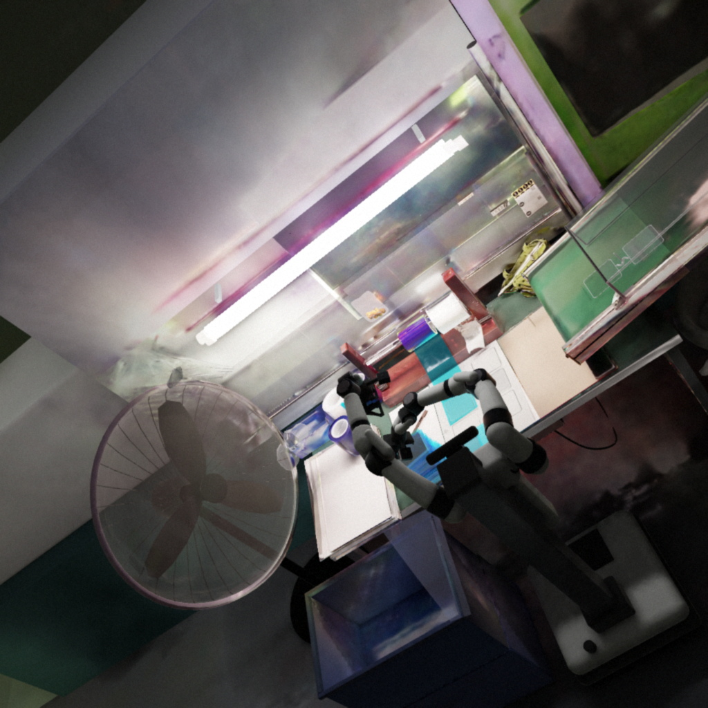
- lens-to-point at (664, 465) distance: 3.17 metres.
- farther from camera (the large fan at (205, 454) vs the clear conveyor cover at (619, 252)): The large fan.
- distance the clear conveyor cover at (619, 252) to the large fan at (205, 454): 1.71 metres.
- sensor-to-crate at (464, 691) distance: 2.87 metres.
- closest to lens, the point at (355, 464) or the green conveyor belt at (568, 299): The green conveyor belt at (568, 299).
